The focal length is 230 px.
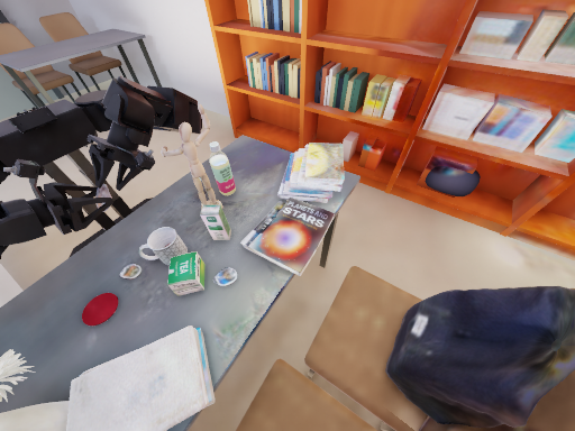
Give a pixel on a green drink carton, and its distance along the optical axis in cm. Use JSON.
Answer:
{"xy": [216, 222], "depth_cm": 67.6}

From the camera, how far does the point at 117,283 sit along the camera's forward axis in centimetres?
65.9

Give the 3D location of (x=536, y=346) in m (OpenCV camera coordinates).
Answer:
(0.496, 0.261, 0.459)

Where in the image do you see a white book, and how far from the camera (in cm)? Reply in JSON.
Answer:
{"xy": [148, 377], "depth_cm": 44.8}

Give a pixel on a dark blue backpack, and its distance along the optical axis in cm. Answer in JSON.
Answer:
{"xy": [440, 338], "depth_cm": 61.7}

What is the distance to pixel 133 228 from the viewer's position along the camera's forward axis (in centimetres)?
78.6

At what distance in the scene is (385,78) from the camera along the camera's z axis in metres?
1.54

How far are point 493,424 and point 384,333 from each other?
0.35 metres

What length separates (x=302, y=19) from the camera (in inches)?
55.43

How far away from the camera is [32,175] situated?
0.41 metres

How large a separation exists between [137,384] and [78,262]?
1.574 feet

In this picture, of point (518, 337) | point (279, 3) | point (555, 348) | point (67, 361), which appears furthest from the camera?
point (279, 3)

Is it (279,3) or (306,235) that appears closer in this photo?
(306,235)

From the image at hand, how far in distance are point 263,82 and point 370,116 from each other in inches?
36.93

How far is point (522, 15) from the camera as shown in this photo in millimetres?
1100

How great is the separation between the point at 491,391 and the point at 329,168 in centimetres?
64.9

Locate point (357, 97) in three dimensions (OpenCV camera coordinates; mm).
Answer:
(486, -820, 1595)

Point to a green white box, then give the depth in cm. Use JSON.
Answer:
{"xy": [184, 265], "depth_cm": 60.8}

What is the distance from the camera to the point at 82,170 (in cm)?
94.9

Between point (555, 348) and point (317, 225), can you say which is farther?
point (317, 225)

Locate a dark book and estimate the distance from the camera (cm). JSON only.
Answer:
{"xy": [290, 231], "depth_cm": 69.8}

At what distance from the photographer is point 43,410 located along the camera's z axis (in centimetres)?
41.5
